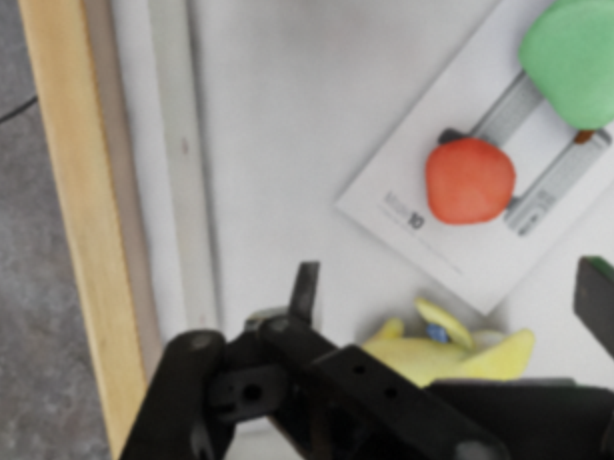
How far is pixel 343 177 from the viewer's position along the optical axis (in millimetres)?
303

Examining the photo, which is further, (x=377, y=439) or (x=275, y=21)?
(x=275, y=21)

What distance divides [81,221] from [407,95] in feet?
0.661

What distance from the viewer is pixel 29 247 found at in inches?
41.40

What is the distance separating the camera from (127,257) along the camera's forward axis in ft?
0.596

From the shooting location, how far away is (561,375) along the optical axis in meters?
0.383

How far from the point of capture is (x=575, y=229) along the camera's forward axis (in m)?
0.332

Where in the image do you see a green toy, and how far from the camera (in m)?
[595, 21], 0.219 m

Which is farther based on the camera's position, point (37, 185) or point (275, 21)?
point (37, 185)

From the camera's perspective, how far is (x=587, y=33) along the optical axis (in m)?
0.224

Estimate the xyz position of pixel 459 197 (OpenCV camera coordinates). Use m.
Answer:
(0.088, -0.020, 0.258)

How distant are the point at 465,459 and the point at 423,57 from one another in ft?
0.837

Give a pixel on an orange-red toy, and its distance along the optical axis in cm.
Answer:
[457, 189], 25.8 cm

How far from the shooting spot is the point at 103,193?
0.169 m

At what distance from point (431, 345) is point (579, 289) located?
0.177 meters

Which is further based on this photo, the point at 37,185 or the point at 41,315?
the point at 41,315

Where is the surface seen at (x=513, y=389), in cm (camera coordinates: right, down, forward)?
(4.3, 3.2, 9.4)

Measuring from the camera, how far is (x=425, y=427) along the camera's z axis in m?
0.079

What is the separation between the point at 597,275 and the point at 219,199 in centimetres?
22.1
